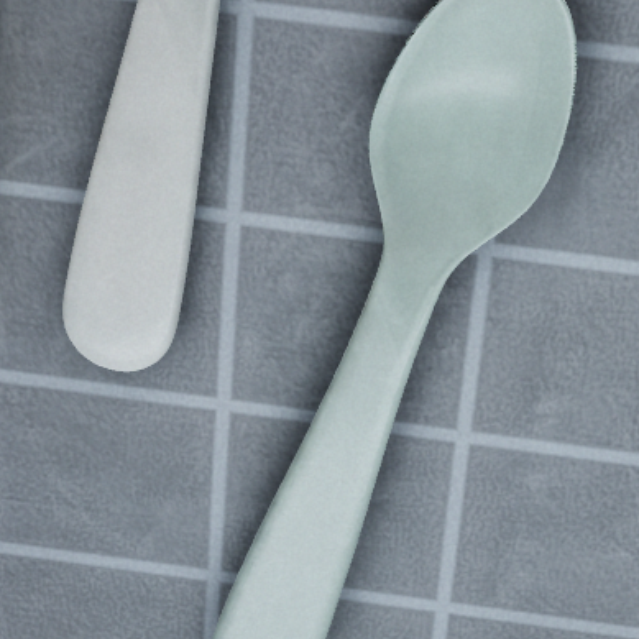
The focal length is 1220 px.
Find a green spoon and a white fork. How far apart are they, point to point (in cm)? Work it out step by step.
Green spoon: at (432, 114), depth ≈ 21.6 cm
White fork: at (125, 217), depth ≈ 22.3 cm
Difference in the image plane ≈ 5.9 cm
Depth difference = 22.3 − 21.6 = 0.7 cm
Total distance = √(difference in the image plane² + depth difference²) = √(5.9² + 0.7²) = 5.9 cm
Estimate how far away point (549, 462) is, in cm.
24.0
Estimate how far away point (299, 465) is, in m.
0.231
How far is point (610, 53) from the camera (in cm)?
21.6
